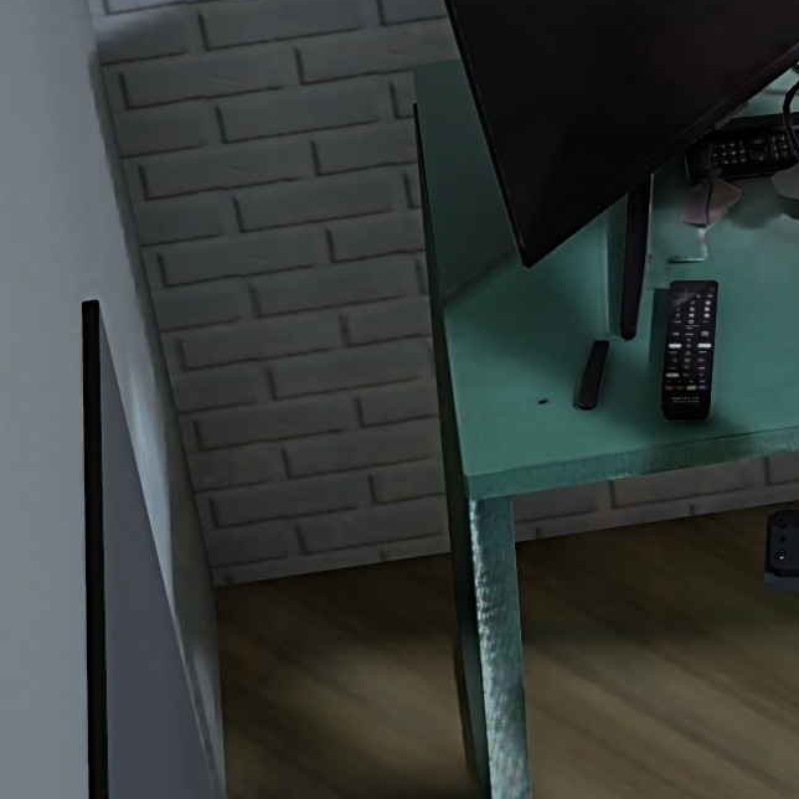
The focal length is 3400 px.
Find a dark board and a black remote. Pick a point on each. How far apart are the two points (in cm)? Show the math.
Dark board: pixel (122, 695), depth ≈ 269.0 cm
Black remote: pixel (689, 319), depth ≈ 309.1 cm
Offset in the image plane ≈ 53.4 cm
Depth offset = 309.1 − 269.0 = 40.1 cm
Total distance = √(offset in the image plane² + depth offset²) = √(53.4² + 40.1²) = 66.8 cm
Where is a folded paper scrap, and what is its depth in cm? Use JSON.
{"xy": [711, 205], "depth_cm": 324.4}
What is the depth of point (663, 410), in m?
3.006
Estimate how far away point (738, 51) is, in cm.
316.9
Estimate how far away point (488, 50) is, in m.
2.935
